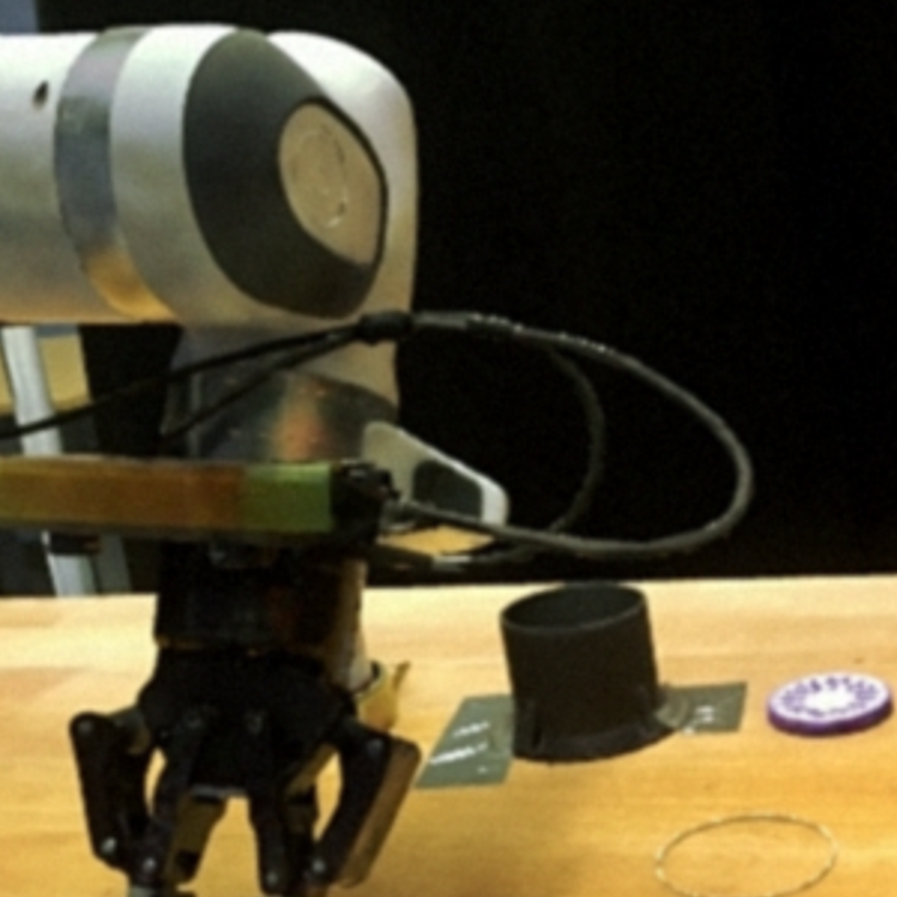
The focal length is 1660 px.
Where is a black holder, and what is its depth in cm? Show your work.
Position in the image: (605, 683)
Opposite edges: (508, 682), (657, 662)
Apparent size = sqrt((657 - 508)^2 + (682 - 662)^2) = 150 px
Actual size ≈ 7.9 cm
Depth = focal length * actual size / apparent size = 1660 * 7.9 / 150 = 87.4 cm
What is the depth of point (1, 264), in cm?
54.9
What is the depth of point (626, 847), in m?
0.75
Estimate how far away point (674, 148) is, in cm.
122.0
